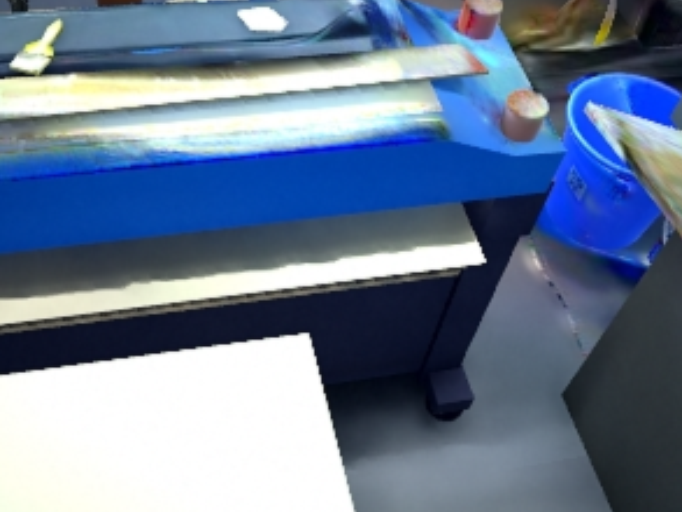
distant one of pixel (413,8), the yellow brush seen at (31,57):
Pixel (413,8)
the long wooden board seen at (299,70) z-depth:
1.83 m
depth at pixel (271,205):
1.82 m
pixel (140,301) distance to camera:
1.85 m
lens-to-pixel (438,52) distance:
1.93 m
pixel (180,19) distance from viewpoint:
1.91 m
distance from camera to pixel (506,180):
1.95 m
